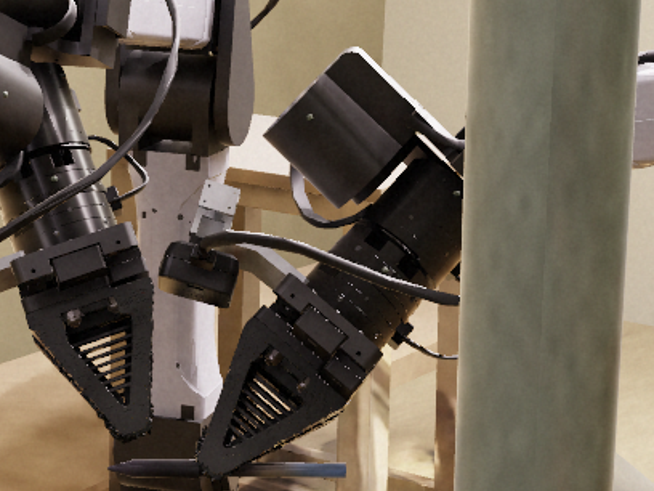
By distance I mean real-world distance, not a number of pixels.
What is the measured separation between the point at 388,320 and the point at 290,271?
5.8 centimetres

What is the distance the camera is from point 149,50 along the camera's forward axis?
108.2cm

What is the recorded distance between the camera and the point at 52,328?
31.92 inches

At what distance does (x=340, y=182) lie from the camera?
852mm

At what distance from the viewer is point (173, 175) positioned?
1099 millimetres

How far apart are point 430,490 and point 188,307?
5.235 ft

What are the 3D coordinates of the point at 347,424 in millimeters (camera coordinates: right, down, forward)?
(28, 251, 2219)

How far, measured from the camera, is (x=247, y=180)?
223.3 centimetres

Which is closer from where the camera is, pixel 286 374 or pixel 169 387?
pixel 286 374

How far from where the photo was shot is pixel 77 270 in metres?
0.801

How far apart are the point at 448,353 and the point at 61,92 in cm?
177.2

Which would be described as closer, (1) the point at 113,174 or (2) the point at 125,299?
(2) the point at 125,299

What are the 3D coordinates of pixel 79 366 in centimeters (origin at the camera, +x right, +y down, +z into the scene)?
(-12.8, 6.3, 81.7)

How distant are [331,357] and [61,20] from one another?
0.730 feet

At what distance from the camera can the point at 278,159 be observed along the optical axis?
7.610 feet

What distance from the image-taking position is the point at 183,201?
1.101 m

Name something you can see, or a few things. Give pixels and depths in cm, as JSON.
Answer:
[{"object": "dark pen", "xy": [303, 470], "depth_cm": 83.6}]

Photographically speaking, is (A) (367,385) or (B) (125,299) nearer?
(B) (125,299)
